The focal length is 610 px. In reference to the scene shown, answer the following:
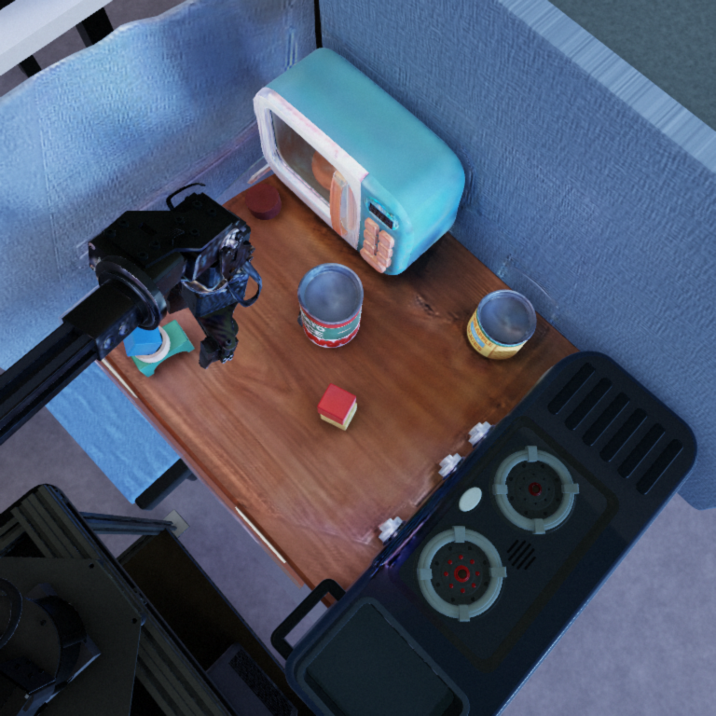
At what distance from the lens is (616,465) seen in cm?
63.4

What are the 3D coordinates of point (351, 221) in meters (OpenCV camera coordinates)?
(-0.007, -0.153, 0.687)

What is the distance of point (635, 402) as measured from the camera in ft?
2.146

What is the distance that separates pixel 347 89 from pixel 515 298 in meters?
0.283

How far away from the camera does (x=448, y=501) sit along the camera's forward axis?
2.025ft

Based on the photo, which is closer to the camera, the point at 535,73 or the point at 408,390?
the point at 535,73

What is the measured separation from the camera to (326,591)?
59.7cm

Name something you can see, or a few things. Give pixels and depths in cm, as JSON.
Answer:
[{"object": "red cube", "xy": [330, 401], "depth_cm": 62.5}, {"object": "teal toy microwave", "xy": [402, 174], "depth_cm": 59.7}, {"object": "tomato sauce can", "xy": [328, 318], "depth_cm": 63.7}, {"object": "green arch block", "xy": [177, 333], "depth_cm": 66.7}, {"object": "dark blue toy stove", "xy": [469, 614], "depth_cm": 58.3}, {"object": "dark red round disc", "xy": [258, 199], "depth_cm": 73.5}]

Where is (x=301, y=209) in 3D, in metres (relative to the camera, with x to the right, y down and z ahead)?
(-0.069, -0.182, 0.751)

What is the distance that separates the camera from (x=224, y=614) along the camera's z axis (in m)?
1.095

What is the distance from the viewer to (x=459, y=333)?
0.714m

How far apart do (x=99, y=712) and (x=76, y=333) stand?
0.413 metres

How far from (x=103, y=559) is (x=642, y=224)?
23.54 inches

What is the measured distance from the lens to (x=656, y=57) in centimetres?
46.4

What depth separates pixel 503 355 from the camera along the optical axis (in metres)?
0.691

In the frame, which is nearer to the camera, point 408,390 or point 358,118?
point 358,118

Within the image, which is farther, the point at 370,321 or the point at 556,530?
the point at 370,321

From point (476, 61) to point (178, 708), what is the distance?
65.2cm
